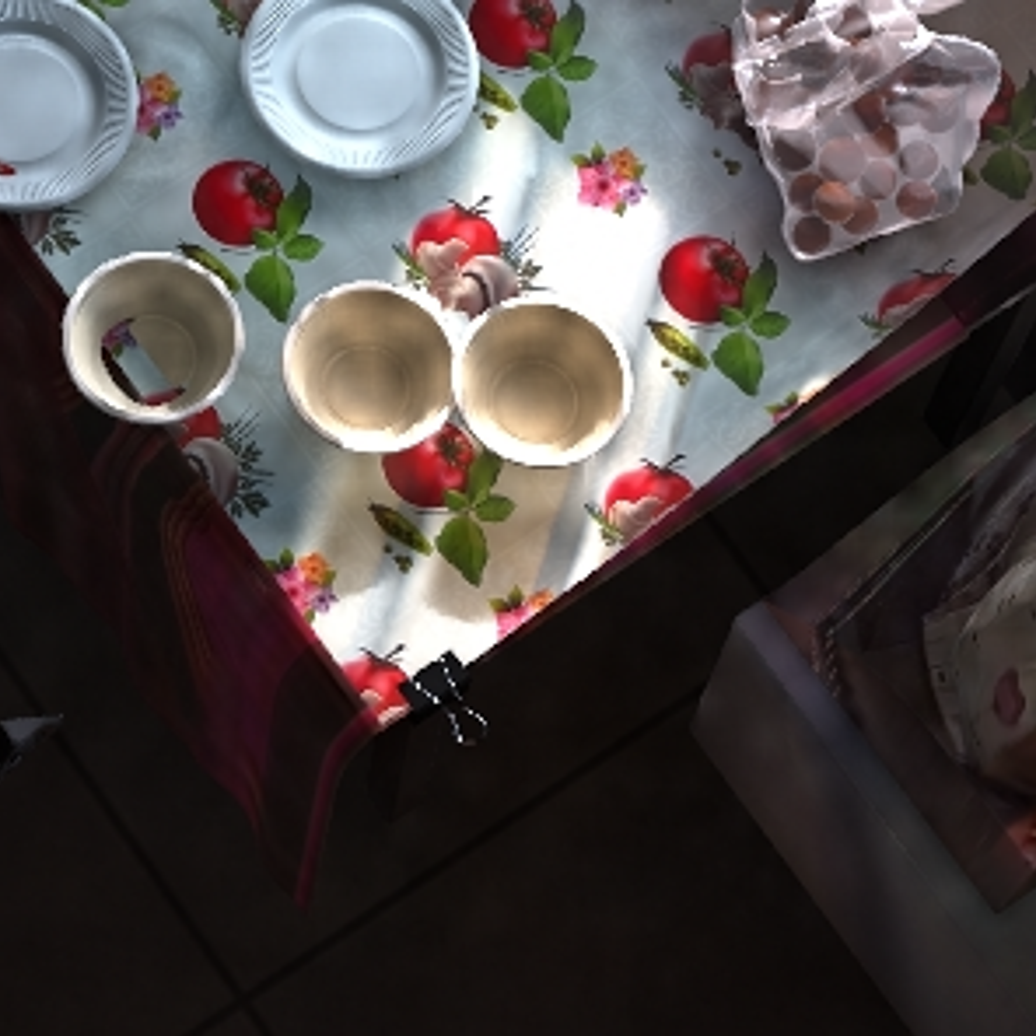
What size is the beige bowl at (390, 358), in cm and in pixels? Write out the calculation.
Real size ≈ 13.2 cm
Edges: (280, 369), (451, 369)
Size in pixels = 451 - 280 = 171 px
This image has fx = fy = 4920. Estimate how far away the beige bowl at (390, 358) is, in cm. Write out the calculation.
Distance = focal length · real size / size in pixels = 4920 · 13.2 / 171 = 379.8 cm
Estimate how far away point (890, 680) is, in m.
3.878
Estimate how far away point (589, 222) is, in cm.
377.4
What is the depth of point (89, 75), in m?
3.788
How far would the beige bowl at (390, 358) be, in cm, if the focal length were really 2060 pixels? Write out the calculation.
Distance = focal length · real size / size in pixels = 2060 · 13.2 / 171 = 159.0 cm
